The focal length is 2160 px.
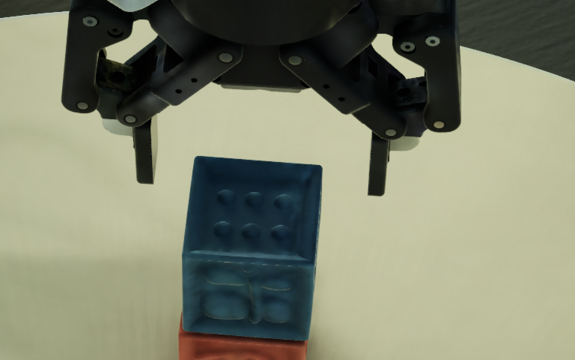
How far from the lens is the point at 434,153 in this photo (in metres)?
1.07

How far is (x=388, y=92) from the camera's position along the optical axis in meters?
0.84

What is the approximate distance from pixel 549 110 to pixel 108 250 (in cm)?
23.6

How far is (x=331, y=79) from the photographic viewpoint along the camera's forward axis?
31.69 inches

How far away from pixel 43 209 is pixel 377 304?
0.550ft

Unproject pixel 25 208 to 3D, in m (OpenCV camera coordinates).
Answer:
(-0.126, 0.014, 1.038)

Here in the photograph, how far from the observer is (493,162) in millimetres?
1065

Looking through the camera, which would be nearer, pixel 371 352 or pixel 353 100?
pixel 353 100

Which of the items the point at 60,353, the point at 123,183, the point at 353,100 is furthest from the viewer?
the point at 123,183

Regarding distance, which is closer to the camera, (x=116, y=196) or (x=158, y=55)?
(x=158, y=55)

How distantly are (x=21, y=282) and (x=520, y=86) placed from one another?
0.28 m

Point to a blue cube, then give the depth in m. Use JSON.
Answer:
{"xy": [270, 212], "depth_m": 0.905}

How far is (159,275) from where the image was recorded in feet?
3.33

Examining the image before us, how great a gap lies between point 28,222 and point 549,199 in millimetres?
252

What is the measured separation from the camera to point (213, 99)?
1085 millimetres

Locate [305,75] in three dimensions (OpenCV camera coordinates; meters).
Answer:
(0.007, -0.039, 0.804)

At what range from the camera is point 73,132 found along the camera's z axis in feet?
3.51

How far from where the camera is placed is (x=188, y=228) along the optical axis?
89.4 centimetres
